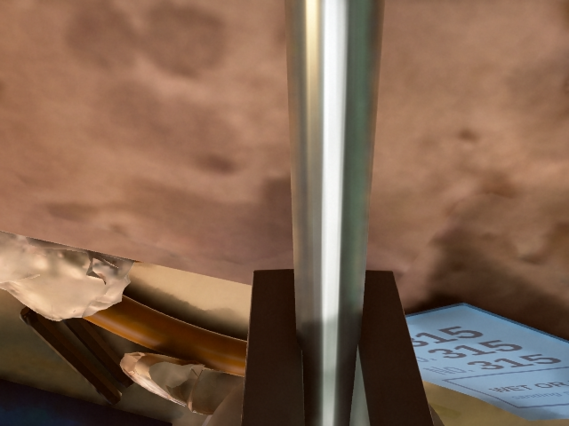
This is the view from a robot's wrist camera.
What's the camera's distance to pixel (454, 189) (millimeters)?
133 millimetres.
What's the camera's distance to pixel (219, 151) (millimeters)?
127 millimetres.
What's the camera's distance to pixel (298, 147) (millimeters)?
61 millimetres.
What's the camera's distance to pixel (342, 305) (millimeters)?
74 millimetres.
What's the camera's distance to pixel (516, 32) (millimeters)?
110 millimetres.
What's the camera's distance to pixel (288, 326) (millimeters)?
86 millimetres.
